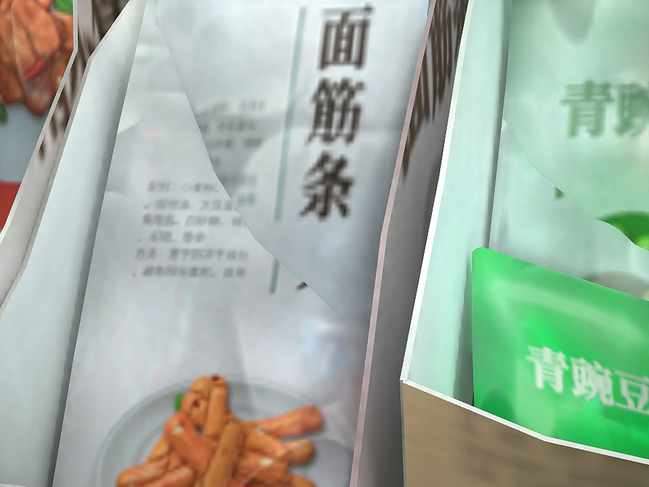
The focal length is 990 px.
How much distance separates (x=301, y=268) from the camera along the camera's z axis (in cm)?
21.6

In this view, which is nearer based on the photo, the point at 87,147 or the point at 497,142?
the point at 87,147

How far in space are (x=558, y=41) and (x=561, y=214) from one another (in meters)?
0.046

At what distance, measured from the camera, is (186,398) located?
0.208 metres

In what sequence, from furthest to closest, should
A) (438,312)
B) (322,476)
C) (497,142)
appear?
(497,142) > (322,476) > (438,312)

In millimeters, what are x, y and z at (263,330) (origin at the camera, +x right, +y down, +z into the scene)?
(-13, 18, 212)

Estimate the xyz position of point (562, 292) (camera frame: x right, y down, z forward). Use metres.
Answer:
(0.052, 0.011, 0.218)

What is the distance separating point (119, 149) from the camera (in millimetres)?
230

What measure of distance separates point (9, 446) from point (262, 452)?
0.166ft

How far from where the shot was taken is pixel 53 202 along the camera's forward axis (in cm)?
21.3

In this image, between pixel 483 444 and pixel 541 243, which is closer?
pixel 483 444

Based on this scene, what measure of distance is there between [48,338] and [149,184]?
4.1cm

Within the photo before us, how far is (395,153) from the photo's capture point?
0.713 ft

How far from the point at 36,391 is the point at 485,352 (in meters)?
0.094

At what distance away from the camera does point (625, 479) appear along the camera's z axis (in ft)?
0.470

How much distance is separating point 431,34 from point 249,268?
6.5 centimetres

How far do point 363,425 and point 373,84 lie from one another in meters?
0.087

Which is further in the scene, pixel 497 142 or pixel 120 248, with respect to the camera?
pixel 497 142

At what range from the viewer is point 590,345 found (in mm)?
213

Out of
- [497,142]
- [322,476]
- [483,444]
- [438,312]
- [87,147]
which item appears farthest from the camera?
[497,142]

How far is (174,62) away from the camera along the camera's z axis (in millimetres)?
236

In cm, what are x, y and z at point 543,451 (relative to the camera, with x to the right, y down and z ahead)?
(3.2, 3.1, 14.6)

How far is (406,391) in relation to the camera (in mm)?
152
